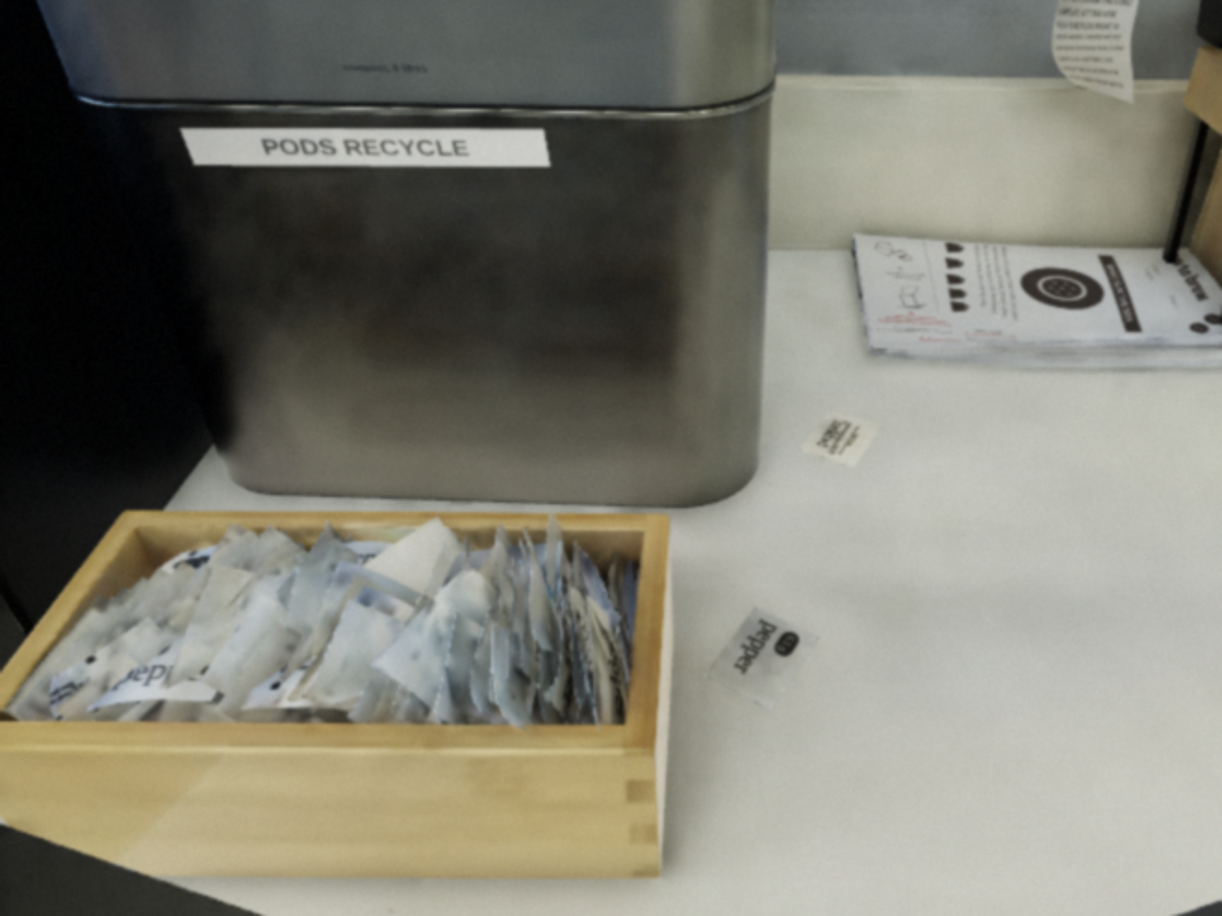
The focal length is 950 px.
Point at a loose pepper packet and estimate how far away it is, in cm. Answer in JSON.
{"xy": [779, 649], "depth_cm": 33.7}
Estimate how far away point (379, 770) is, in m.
0.239
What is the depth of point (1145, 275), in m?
0.548
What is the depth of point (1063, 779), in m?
0.298
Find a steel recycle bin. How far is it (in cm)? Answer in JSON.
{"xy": [512, 171], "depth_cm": 31.3}
